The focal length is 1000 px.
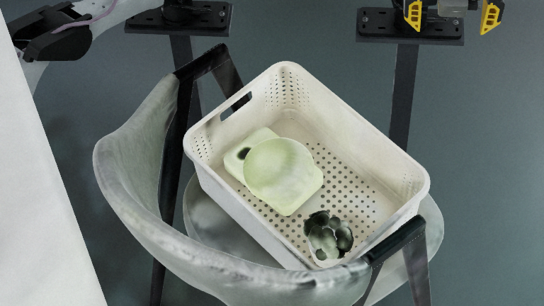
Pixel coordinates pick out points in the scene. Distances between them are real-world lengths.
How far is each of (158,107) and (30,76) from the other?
22.8 centimetres

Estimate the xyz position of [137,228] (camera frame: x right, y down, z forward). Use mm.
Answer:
(-184, 103, 1363)

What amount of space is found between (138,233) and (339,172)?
51.9cm

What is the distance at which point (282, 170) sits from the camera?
1.71m

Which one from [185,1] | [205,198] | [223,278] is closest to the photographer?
[223,278]

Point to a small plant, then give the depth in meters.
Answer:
(330,242), 1.612 meters

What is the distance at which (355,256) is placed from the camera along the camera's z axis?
1558 millimetres

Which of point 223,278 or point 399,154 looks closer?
point 223,278

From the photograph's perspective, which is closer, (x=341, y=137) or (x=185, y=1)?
(x=341, y=137)

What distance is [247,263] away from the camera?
141.6 centimetres

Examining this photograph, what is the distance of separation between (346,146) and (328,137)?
4.7cm

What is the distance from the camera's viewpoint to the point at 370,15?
197.2cm

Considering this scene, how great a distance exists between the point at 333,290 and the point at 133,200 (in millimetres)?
328

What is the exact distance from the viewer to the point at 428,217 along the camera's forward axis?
5.707 ft

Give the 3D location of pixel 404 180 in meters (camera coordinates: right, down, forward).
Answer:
(0.224, 0.047, 1.698)

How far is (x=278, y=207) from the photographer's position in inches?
68.16

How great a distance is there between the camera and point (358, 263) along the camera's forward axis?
1485mm

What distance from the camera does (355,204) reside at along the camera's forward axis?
1.76 meters
